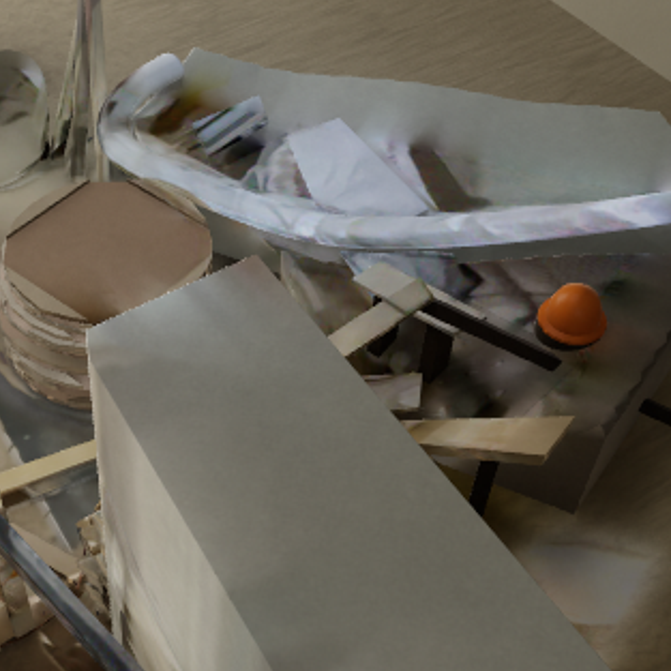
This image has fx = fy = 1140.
Input: distance camera the spot at (x=144, y=389)
Give it in meters. Digits only.
Output: 1.78
Input: If I'm looking through this camera, how far away is the spot at (x=500, y=569)? Give it in meters. Digits only.
Output: 1.59
Input: What is the depth value of the spot at (x=421, y=440)? Give it in meters. Digits only.
Output: 2.93
